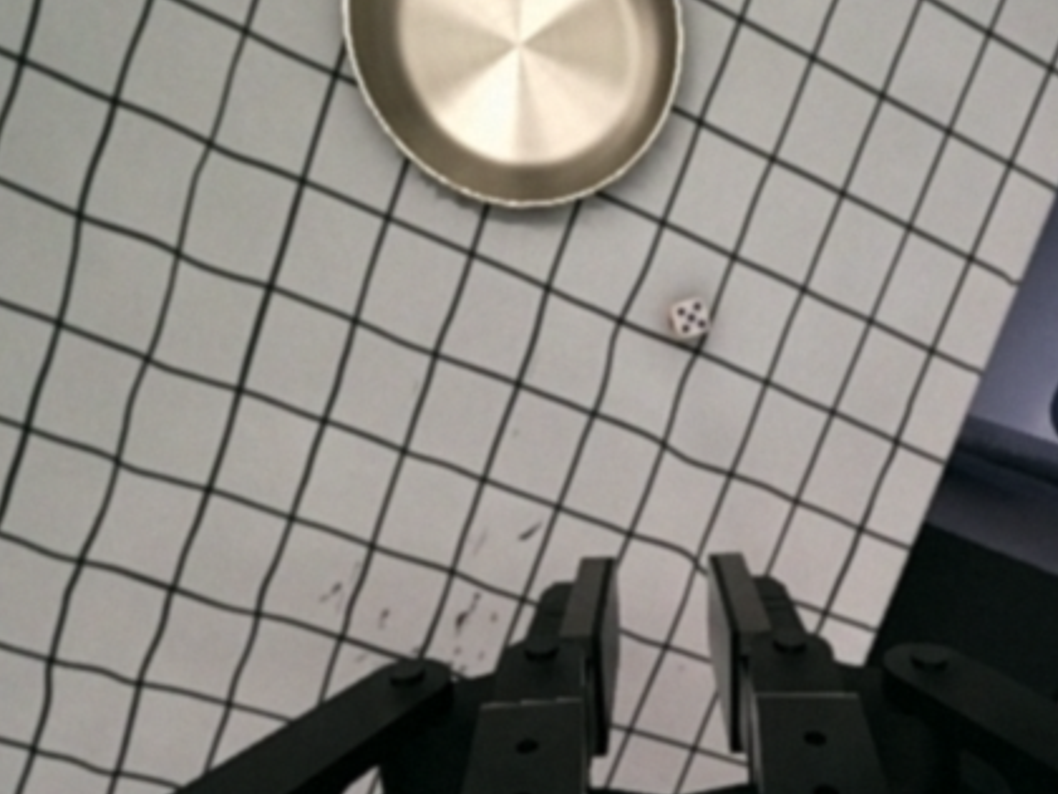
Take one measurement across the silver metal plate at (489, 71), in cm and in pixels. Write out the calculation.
Physical size ≈ 13.7 cm
Edge pixels: (343, 22), (682, 22)
Size in the image = 682 - 343 = 339 px
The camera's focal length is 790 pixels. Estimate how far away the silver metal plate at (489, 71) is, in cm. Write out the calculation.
Distance from the camera = focal length * physical size / size in the image = 790 * 13.7 / 339 = 31.9 cm
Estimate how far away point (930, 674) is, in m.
0.11
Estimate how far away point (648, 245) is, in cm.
36.0
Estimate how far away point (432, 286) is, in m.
0.35
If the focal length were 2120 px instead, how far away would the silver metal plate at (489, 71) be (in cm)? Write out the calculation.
Distance from the camera = focal length * physical size / size in the image = 2120 * 13.7 / 339 = 85.7 cm
